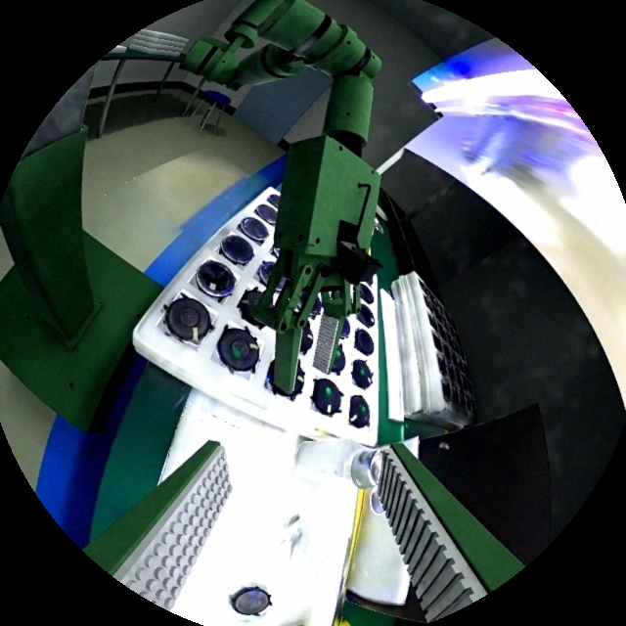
### Estimate the true distance between the watch case @ (x=193, y=317) and the white tray @ (x=193, y=367). Round it. Write numbers in words.
Five centimetres

### Tell me how far into the scene the white dispenser bottle @ (x=322, y=469) sits, measured from the camera. Round it. Write numbers in words.
Twenty-one centimetres

### How far from the camera would you say the watch case @ (x=193, y=317) is? Round it. Write numbers in words.
Twenty-one centimetres

